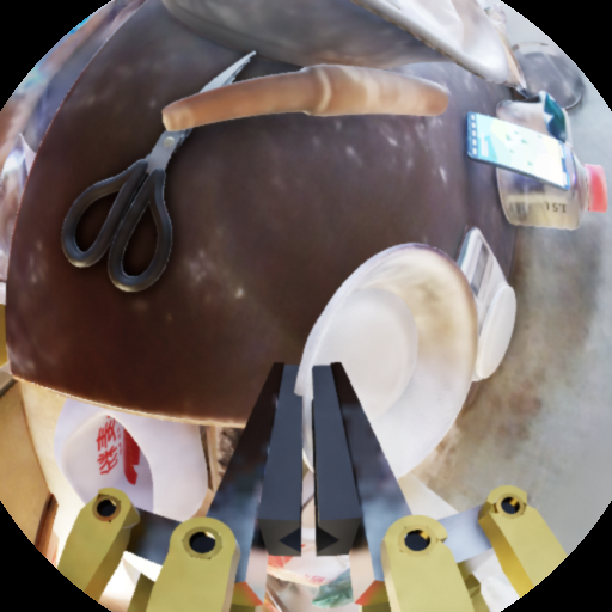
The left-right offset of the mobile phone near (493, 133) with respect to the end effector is 23.7 cm to the right.
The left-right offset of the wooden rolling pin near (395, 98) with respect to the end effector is 6.6 cm to the right.
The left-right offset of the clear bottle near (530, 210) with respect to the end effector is 32.6 cm to the right.
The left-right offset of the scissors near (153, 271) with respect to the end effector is 8.5 cm to the left.
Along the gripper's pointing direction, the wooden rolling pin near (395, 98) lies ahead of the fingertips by 7.2 cm.
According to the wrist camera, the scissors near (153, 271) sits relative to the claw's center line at 4.7 cm up.
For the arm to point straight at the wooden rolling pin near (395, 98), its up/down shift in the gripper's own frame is 17.7 cm up.
